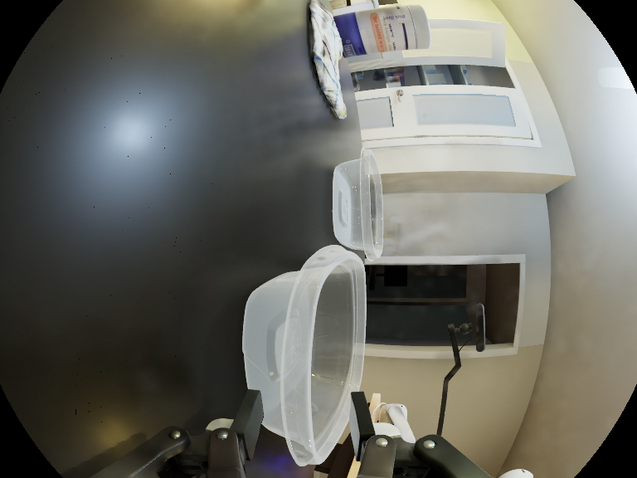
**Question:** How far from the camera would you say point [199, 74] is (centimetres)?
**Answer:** Approx. 10.9 cm.

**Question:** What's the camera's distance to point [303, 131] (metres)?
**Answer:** Approx. 0.256 m.

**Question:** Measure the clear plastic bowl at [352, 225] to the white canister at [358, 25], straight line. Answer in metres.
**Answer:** Approx. 0.409 m.

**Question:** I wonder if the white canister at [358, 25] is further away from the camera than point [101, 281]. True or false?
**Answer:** True.

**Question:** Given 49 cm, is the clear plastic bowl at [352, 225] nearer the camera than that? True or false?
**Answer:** True.

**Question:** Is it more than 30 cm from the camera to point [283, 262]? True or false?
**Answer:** False.

